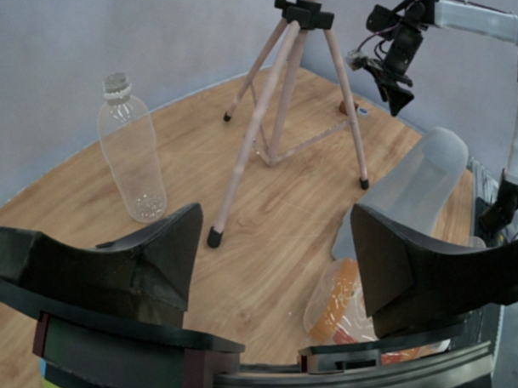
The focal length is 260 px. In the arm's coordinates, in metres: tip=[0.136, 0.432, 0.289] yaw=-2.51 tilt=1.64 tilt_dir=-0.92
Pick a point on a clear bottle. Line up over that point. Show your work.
Clear bottle: at (135, 165)
Going straight down, the gripper lands at: (246, 300)
Error right in the picture ≈ -0.137 m
Error up in the picture ≈ 0.090 m
Picture right, in the arm's axes = (cos(yaw), sin(yaw)) = (cos(-2.51), sin(-2.51)) = (-0.807, -0.590)
Picture up, in the arm's axes = (-sin(yaw), cos(yaw)) = (0.590, -0.807)
Move = error right * picture right + error up * picture up = -0.137 * (-0.807, -0.590) + 0.090 * (0.590, -0.807) = (0.164, 0.008) m
Goal = tip + move = (0.136, 0.432) + (0.164, 0.008) = (0.300, 0.440) m
Distance to move = sqrt(0.164^2 + 0.008^2) = 0.164 m
Lined up before the move (within 0.02 m)? 0.164 >= 0.02, so no
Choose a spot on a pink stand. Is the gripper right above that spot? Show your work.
Pink stand: at (308, 16)
Going straight down, the gripper lands at: (246, 300)
Error right in the picture ≈ 0.024 m
Error up in the picture ≈ 0.221 m
Picture right, in the arm's axes = (cos(yaw), sin(yaw)) = (cos(-2.51), sin(-2.51)) = (-0.807, -0.590)
Picture up, in the arm's axes = (-sin(yaw), cos(yaw)) = (0.590, -0.807)
Move = error right * picture right + error up * picture up = 0.024 * (-0.807, -0.590) + 0.221 * (0.590, -0.807) = (0.111, -0.193) m
Goal = tip + move = (0.136, 0.432) + (0.111, -0.193) = (0.247, 0.239) m
Distance to move = sqrt(0.111^2 + (-0.193)^2) = 0.223 m
Lined up (within 0.02 m)? 0.223 >= 0.02, so no
